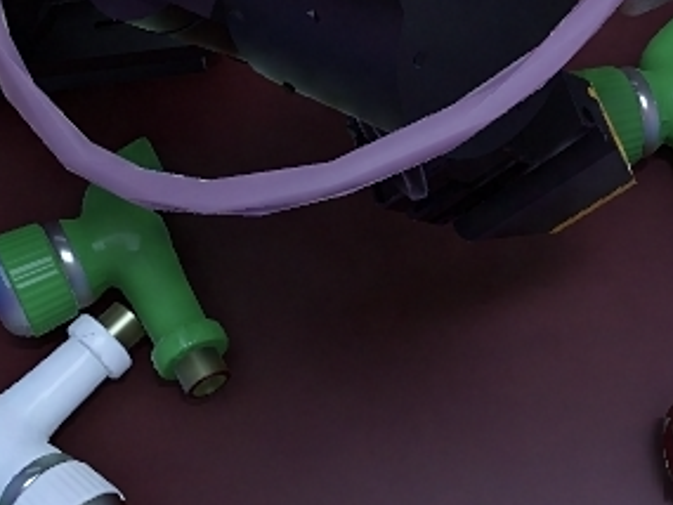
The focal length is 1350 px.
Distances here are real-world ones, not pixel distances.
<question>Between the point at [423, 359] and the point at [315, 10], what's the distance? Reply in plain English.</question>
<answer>That's roughly 9.8 inches.</answer>
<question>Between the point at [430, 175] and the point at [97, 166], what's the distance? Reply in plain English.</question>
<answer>That's roughly 6.6 inches.</answer>
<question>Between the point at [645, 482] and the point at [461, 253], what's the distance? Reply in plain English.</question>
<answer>That's roughly 4.5 inches.</answer>
